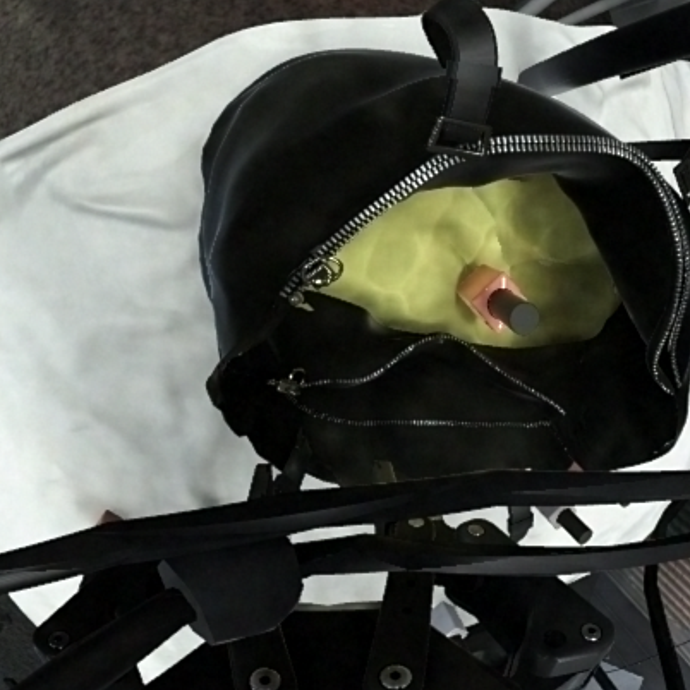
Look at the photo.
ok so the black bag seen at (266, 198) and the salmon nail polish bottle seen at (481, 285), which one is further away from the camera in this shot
the salmon nail polish bottle
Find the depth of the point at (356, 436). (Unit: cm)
roughly 25 centimetres
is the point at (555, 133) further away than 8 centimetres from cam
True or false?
true
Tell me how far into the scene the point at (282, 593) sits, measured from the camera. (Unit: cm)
roughly 5 centimetres
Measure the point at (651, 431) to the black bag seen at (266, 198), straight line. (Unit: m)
roughly 0.23 metres
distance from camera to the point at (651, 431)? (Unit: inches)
roughly 8 inches
